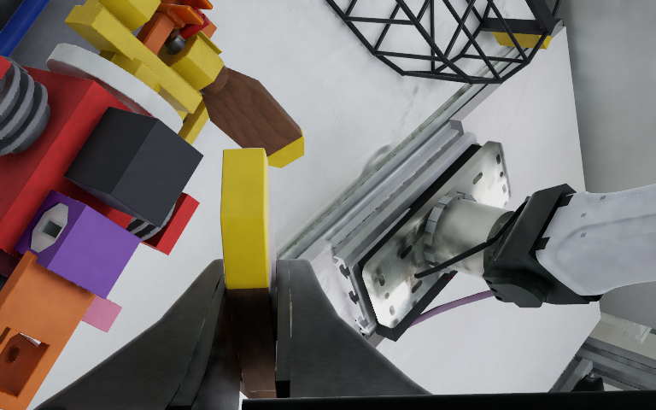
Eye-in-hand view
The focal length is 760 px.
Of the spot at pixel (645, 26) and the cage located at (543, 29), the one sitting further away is the spot at pixel (645, 26).
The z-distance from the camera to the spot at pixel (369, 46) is 61.3cm.
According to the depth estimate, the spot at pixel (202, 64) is 31.4cm from the camera.
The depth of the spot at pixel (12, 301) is 24.6cm.
